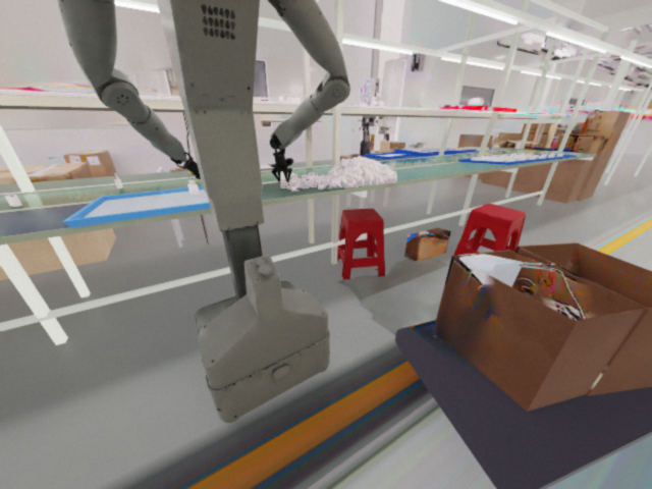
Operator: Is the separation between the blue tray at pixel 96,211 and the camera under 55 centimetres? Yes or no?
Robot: no
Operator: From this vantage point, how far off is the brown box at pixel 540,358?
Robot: 77.9 centimetres
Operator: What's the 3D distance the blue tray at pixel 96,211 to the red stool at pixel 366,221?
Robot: 140.8 centimetres
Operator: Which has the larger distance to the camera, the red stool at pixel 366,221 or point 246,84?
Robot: the red stool at pixel 366,221
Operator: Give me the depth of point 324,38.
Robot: 85.4 centimetres
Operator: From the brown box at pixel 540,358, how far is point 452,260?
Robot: 40.9 centimetres
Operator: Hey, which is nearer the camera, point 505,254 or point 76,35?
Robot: point 76,35
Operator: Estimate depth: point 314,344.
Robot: 101.0 centimetres
